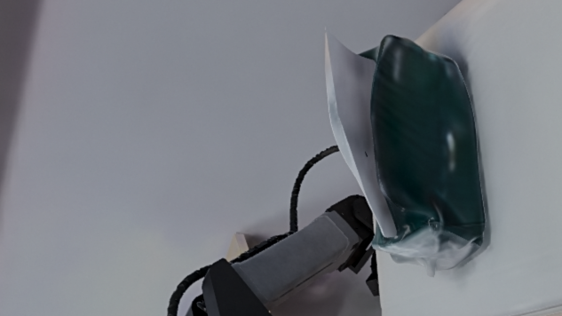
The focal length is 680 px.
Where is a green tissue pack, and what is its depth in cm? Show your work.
Position in the image: (397, 142)
Opposite edges: (393, 35), (417, 265)
Size in pixels = √((417 − 393)² + (265 − 35)²) = 231 px
True size ≈ 17.8 cm
Depth = focal length × true size ÷ size in pixels = 680 × 17.8 ÷ 231 = 52.4 cm
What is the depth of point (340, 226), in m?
0.810
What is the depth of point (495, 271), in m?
0.484
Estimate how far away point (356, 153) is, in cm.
49.4
